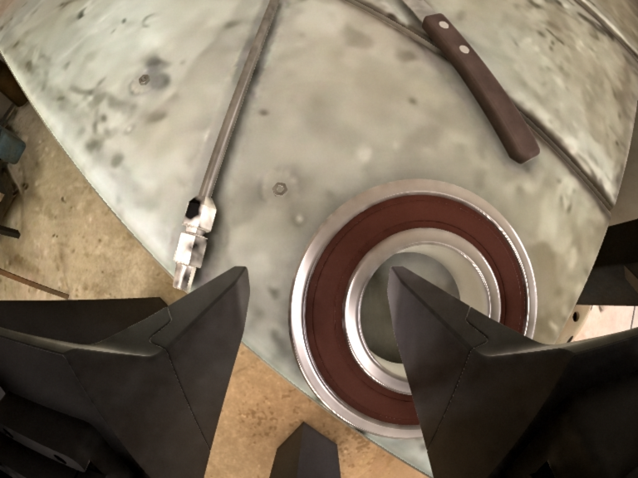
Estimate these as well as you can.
[INFO] the silver ball bearing seen at x=486, y=259 distance from viewpoint: 11.4 centimetres
[INFO] the long thin metal rod seen at x=202, y=218 z-depth: 13.1 centimetres
[INFO] sensor-to-point x=220, y=238 distance: 14.1 centimetres
[INFO] point x=354, y=354 distance from lens: 10.8 centimetres
